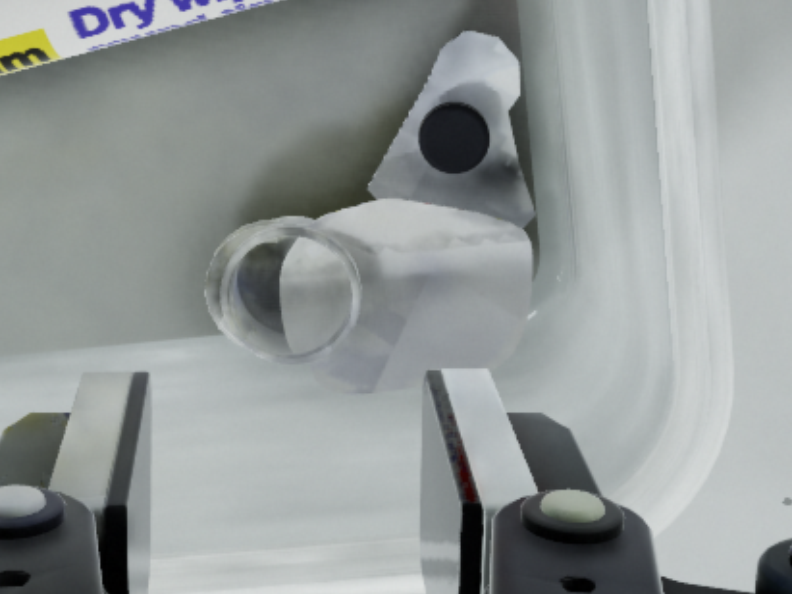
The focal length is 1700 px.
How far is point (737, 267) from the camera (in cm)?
25.3
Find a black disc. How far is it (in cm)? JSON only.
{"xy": [457, 134], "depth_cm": 24.0}
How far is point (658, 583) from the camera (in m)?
0.116
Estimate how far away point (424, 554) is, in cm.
16.5
